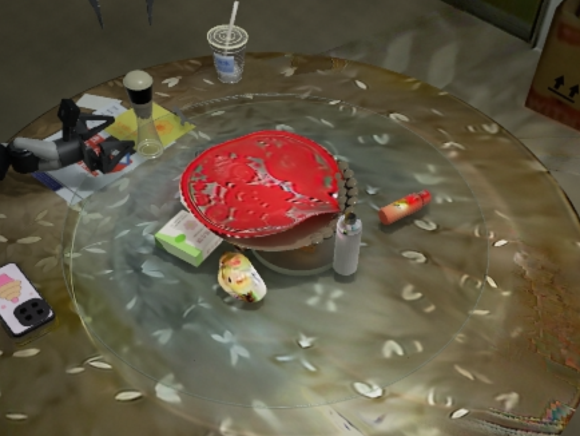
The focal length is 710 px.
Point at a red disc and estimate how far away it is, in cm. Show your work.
Position in the image: (269, 195)
Endpoints: (187, 207), (335, 161)
Apparent span = sqrt((335 - 187)^2 + (207 - 161)^2) = 155 px
Real span: about 32.3 cm
Distance = focal length * real span / apparent span = 710 * 32.3 / 155 = 148.0 cm
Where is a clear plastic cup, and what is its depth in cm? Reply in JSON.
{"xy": [230, 74], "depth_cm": 178.8}
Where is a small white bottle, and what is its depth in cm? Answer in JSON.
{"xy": [348, 252], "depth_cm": 136.0}
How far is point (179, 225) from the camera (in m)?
1.415
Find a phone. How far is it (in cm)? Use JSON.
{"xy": [6, 281], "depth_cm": 133.9}
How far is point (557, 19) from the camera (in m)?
2.841
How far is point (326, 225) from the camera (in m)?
1.387
